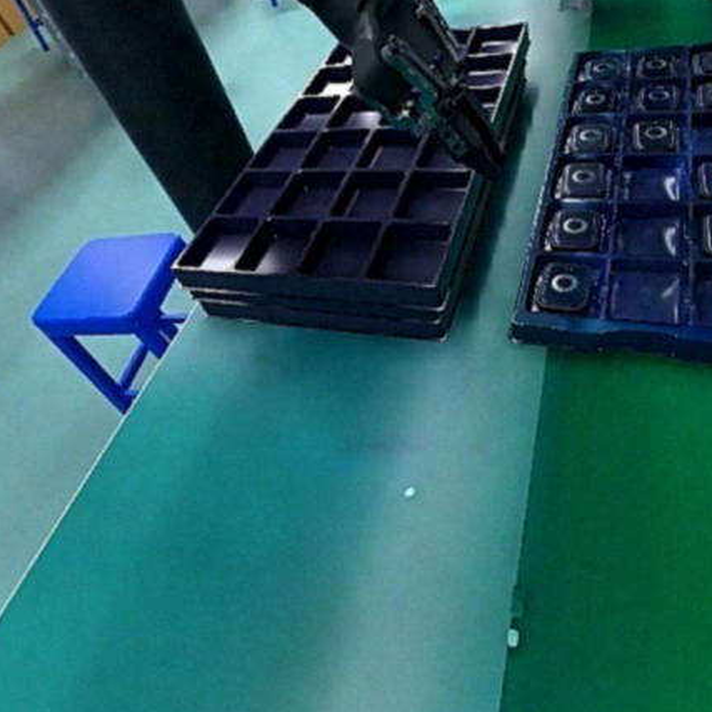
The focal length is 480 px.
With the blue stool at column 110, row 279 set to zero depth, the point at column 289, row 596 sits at -85.0 cm.
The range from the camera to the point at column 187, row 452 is 40.7 cm.
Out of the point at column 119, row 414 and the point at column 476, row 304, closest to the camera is the point at column 476, row 304.
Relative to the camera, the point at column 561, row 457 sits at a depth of 31.4 cm.
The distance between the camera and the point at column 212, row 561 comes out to 34.0 cm.
